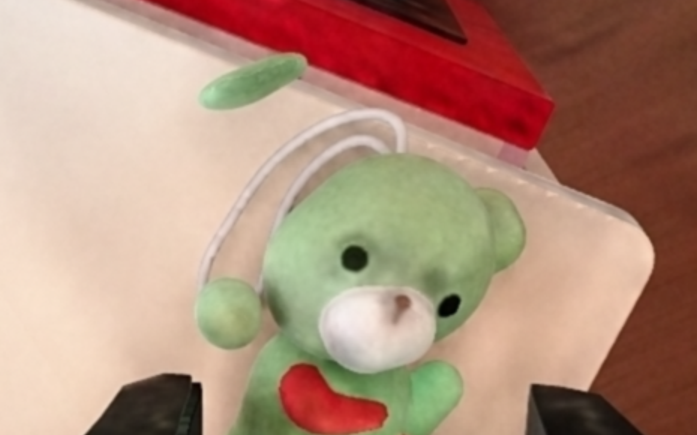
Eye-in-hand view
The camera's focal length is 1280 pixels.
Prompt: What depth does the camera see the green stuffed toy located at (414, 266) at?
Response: 18.4 cm

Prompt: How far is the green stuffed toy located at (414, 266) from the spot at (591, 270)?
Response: 4.7 cm

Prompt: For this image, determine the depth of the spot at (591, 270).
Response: 21.9 cm

